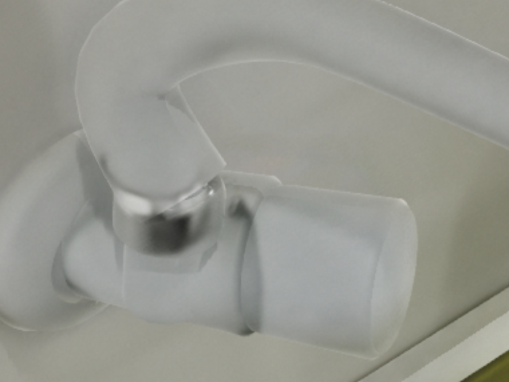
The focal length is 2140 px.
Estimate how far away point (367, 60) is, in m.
0.444
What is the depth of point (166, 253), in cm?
50.9
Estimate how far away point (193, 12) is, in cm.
47.2
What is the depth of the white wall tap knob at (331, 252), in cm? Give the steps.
Actual span: about 3.8 cm
Edges: (313, 345), (344, 191)
Span in pixels = sqrt((344 - 313)^2 + (345 - 191)^2) = 157 px
Depth = focal length * actual span / span in pixels = 2140 * 3.8 / 157 = 51.8 cm
